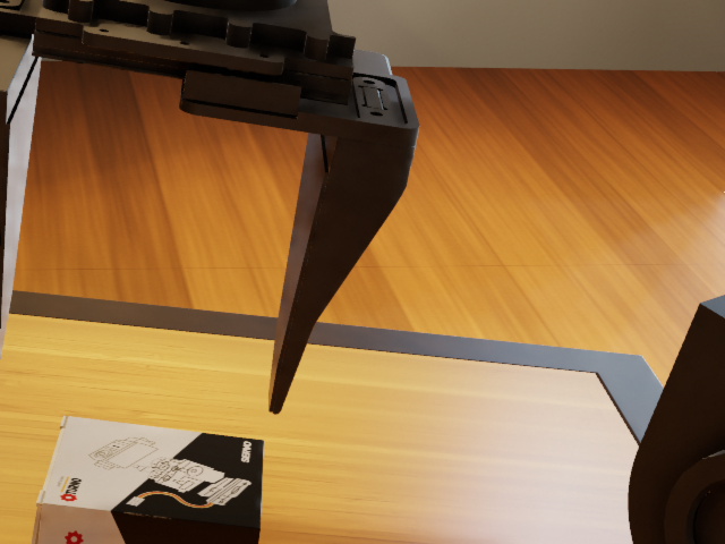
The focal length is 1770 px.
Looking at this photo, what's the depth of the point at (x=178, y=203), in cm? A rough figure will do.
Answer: 244 centimeters.
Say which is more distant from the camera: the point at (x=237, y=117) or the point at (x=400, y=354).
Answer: The point at (x=400, y=354).
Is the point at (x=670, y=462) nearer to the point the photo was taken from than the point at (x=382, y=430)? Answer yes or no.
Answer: Yes.
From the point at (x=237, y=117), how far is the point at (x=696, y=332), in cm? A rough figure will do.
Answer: 14 centimeters.
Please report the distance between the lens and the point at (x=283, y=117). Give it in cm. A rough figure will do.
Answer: 44 centimeters.
